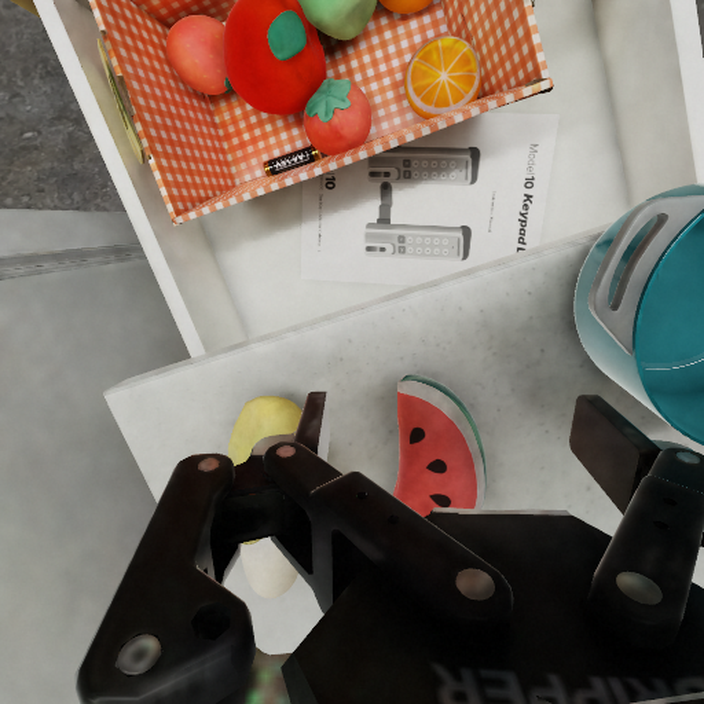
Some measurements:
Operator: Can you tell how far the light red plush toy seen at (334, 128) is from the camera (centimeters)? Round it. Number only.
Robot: 34
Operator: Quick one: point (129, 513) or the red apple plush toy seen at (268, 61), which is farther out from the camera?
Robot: point (129, 513)
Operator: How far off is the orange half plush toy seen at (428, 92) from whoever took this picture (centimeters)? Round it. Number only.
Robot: 33
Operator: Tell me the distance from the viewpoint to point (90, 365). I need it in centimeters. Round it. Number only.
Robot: 40
